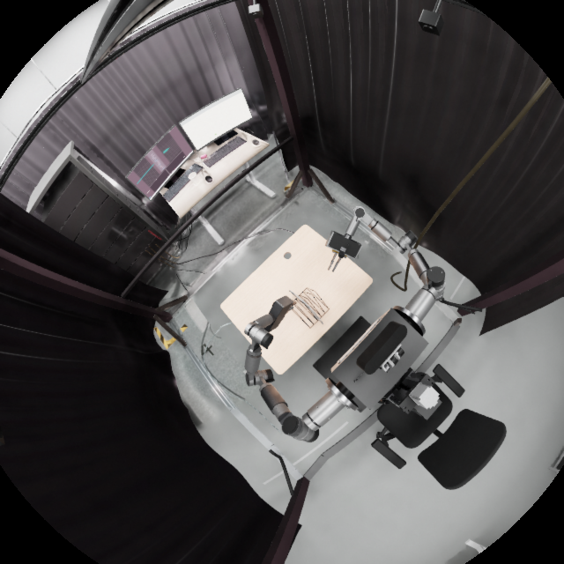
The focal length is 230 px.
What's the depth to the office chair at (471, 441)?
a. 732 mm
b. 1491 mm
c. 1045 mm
a. 732 mm
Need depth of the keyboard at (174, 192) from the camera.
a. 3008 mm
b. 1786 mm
b. 1786 mm
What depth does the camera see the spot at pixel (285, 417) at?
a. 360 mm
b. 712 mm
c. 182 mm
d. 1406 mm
b. 712 mm
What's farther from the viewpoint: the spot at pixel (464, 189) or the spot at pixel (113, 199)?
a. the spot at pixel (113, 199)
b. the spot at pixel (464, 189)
a. the spot at pixel (113, 199)
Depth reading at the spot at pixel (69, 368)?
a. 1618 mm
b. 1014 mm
b. 1014 mm
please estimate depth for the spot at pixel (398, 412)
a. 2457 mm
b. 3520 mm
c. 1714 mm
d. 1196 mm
d. 1196 mm
